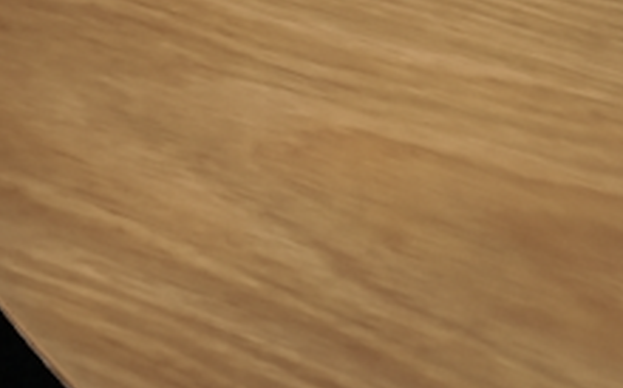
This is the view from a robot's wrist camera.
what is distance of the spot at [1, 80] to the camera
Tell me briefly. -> Close to 0.330 m.
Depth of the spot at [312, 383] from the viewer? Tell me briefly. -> Around 0.287 m.
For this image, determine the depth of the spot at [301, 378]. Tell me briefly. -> It's about 0.288 m away.
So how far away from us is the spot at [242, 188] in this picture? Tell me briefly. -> Maybe 0.312 m.
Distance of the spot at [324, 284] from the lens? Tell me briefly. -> The depth is 0.298 m.
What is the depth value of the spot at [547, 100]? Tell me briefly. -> Estimated at 0.320 m.
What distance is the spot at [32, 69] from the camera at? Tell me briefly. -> Estimated at 0.331 m.
